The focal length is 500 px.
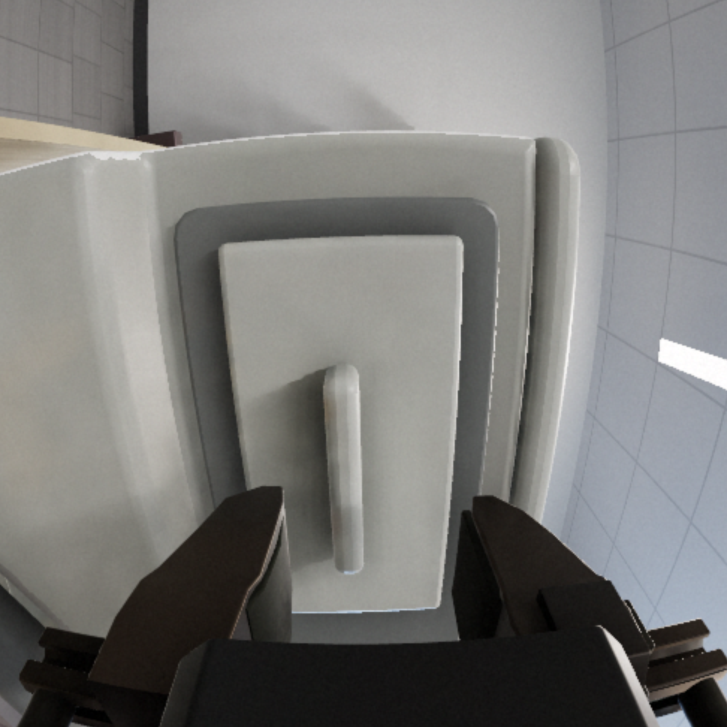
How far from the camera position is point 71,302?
0.087 meters

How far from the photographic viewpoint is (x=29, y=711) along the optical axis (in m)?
0.042

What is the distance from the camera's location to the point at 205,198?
0.098 m

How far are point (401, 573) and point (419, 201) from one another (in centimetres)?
9.2

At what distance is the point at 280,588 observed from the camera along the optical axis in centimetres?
7.3

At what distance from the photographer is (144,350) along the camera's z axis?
0.101m

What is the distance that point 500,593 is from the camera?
60 millimetres

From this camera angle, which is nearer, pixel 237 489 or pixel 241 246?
pixel 241 246

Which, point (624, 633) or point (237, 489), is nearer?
point (624, 633)

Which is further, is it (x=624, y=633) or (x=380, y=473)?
(x=380, y=473)

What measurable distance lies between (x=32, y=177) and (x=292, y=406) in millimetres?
73

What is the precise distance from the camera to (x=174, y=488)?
0.113m

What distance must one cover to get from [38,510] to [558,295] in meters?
0.135

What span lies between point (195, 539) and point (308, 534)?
0.170 feet

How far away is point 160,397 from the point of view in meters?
0.108

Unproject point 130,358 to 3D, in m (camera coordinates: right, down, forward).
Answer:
(-0.049, -0.002, 0.097)

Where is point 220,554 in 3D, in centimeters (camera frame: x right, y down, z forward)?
(-2.1, 2.7, 6.6)
